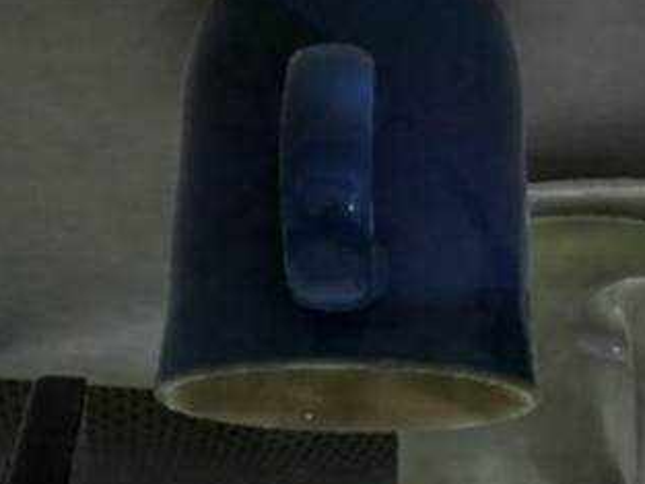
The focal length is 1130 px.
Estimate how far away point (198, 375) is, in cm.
16.5
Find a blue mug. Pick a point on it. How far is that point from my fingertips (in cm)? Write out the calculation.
Where the fingertips would meet: at (378, 412), depth: about 17.4 cm
Blue mug: at (402, 291), depth: about 15.9 cm
Forward = object depth - fingertip depth = 15.9 - 17.4 = -1.5 cm
Right of the fingertips: about 0.2 cm
Down from the fingertips: about -1.7 cm
Straight-line distance = sqrt(forward^2 + right^2 + down^2) = sqrt((-1.5)^2 + 0.2^2 + (-1.7)^2) = 2.3 cm
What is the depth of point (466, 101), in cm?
16.9
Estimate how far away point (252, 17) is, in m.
0.17
